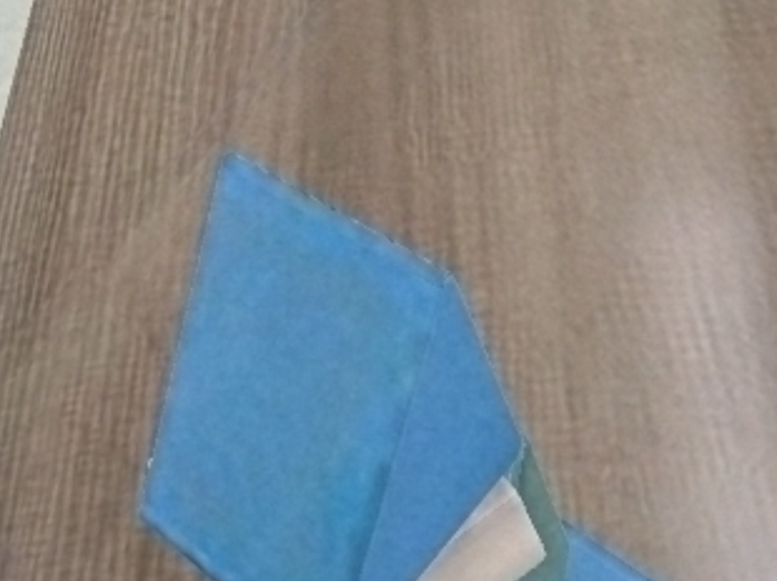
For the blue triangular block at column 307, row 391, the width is 3.3 centimetres.
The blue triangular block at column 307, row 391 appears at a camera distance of 11.4 centimetres.
